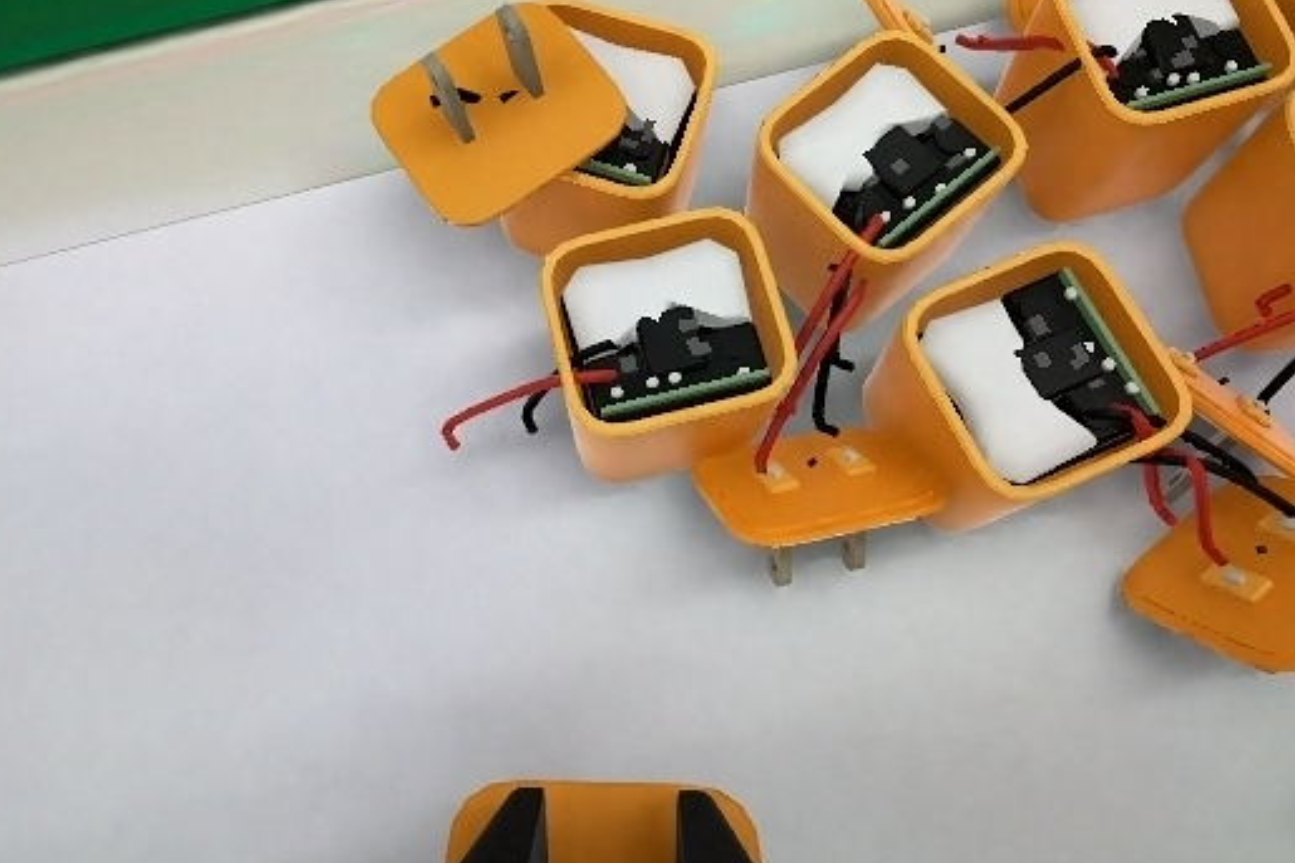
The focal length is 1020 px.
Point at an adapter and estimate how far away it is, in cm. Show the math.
Location: (577, 137)
Edges: (387, 82), (697, 165)
Span in the image = √((697 - 387)² + (165 - 82)²) = 321 px
Actual span ≈ 5.0 cm
Distance = focal length × actual span / span in the image = 1020 × 5.0 / 321 = 15.9 cm
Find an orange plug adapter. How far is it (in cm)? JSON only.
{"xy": [634, 330], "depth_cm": 15.0}
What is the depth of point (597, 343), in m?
0.147
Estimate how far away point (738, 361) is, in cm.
14.9
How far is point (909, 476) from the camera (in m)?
0.154
